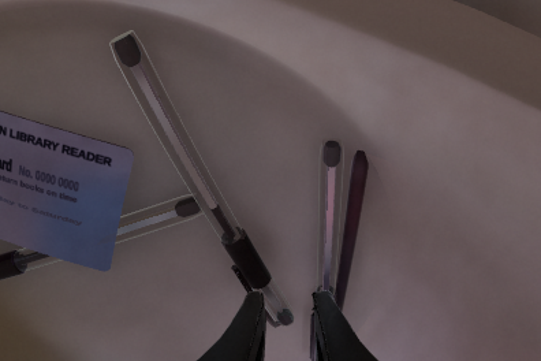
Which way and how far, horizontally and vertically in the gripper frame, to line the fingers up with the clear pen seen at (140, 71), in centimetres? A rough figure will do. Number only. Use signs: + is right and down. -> [-4, -8]
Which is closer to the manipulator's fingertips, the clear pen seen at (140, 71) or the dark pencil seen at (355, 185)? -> dark pencil
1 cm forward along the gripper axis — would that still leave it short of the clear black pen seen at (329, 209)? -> yes
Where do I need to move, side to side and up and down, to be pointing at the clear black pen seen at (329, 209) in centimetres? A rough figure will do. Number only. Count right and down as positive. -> [1, -2]
